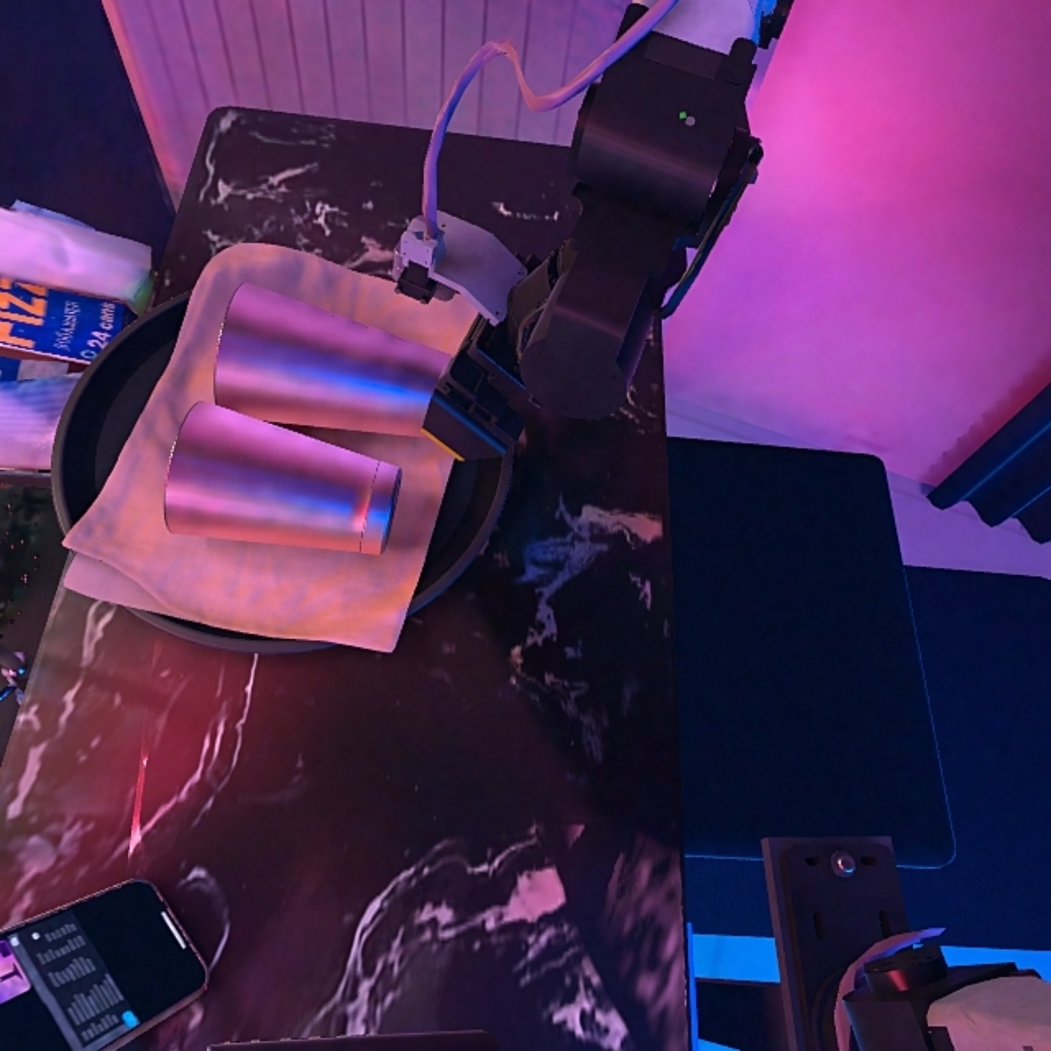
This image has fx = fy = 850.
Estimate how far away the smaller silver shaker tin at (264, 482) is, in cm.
50.6
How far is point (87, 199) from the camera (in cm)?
167.8
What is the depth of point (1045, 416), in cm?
159.5
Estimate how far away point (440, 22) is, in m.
1.340
